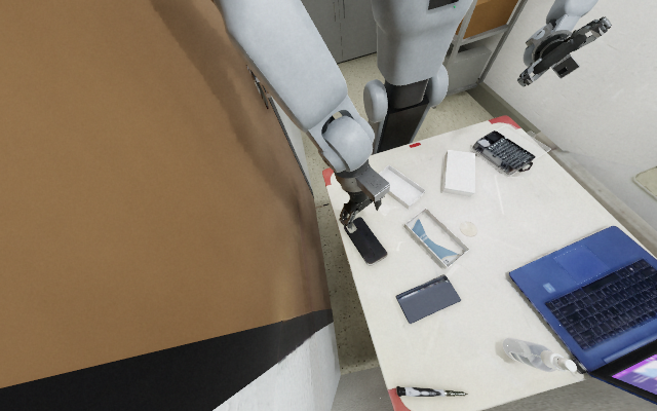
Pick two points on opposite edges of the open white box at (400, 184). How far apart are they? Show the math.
Actual span ≈ 9.6 cm
Edge pixels: (391, 197), (406, 176)
Apparent span = √((406 − 391)² + (197 − 176)²) = 26 px
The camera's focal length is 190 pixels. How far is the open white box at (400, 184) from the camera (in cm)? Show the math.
Distance = focal length × actual span ÷ apparent span = 190 × 9.6 ÷ 26 = 70.2 cm
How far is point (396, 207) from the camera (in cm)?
67.3
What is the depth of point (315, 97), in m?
0.276
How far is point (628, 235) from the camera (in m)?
0.534
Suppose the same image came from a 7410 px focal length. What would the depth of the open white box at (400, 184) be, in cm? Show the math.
Distance = focal length × actual span ÷ apparent span = 7410 × 9.6 ÷ 26 = 2736.0 cm
